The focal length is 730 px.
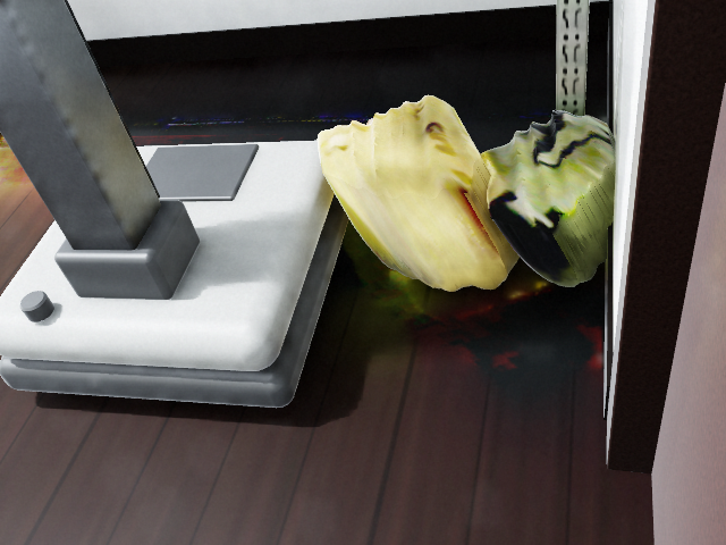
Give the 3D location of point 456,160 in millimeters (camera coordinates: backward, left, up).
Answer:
(-1095, -140, 167)

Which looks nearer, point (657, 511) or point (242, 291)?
point (657, 511)

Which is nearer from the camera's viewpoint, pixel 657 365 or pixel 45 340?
pixel 657 365

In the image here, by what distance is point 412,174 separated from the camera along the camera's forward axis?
42.57 inches

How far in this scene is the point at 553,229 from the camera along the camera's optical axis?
3.511 ft

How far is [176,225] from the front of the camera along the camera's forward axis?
1050mm

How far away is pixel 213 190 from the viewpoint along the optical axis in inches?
47.42

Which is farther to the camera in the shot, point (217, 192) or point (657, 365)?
point (217, 192)

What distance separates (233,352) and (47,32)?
0.449m

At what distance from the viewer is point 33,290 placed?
1115 mm

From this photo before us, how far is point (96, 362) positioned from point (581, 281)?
29.20 inches

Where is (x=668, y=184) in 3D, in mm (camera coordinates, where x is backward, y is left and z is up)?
(-615, -257, 74)

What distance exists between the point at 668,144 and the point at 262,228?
66.7cm

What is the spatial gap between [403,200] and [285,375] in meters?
0.308

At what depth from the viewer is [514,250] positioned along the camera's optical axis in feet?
3.720

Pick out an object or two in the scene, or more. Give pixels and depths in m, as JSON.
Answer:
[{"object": "green bag", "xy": [551, 201], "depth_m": 1.077}, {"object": "yellow sack", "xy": [397, 198], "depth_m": 1.086}]

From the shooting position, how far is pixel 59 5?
844 millimetres

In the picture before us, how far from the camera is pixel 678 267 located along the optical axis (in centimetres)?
67.7
